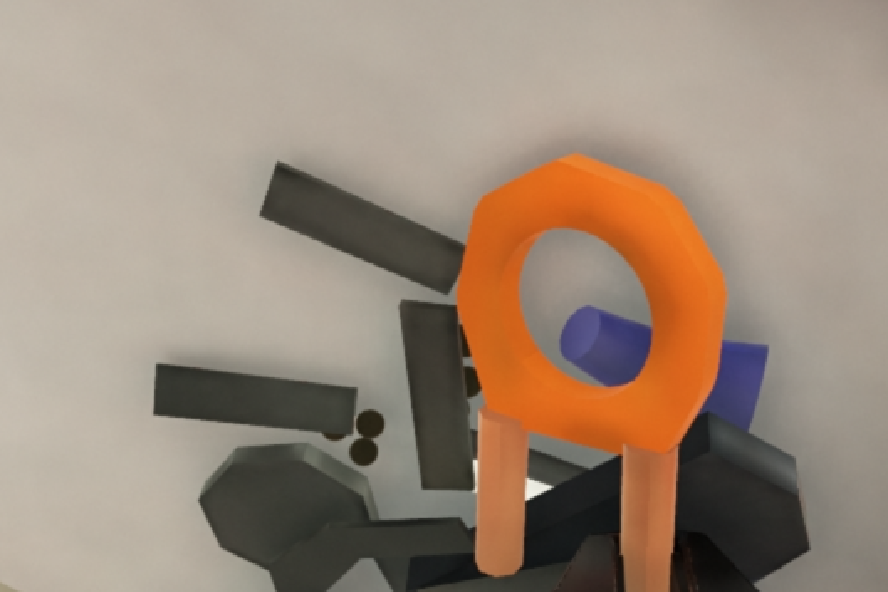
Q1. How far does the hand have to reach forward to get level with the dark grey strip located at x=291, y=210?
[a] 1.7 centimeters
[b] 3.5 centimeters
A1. [a] 1.7 centimeters

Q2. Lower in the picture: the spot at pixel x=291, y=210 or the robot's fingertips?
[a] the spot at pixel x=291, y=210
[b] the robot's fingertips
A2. [b] the robot's fingertips

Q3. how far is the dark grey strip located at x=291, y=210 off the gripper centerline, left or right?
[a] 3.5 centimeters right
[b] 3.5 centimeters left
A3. [b] 3.5 centimeters left

